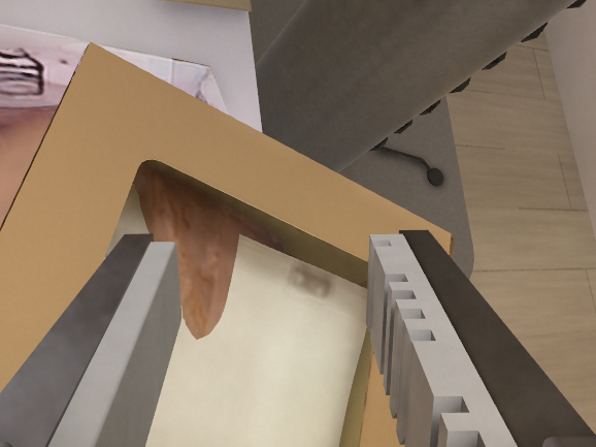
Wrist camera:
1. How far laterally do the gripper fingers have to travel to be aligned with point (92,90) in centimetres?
5.9 cm to the left.
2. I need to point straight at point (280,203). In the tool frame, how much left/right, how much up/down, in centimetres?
0.2 cm to the right, 3.6 cm down.
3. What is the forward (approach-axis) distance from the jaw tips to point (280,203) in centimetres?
14.6 cm.
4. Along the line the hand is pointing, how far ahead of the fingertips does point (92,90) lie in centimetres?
13.7 cm.
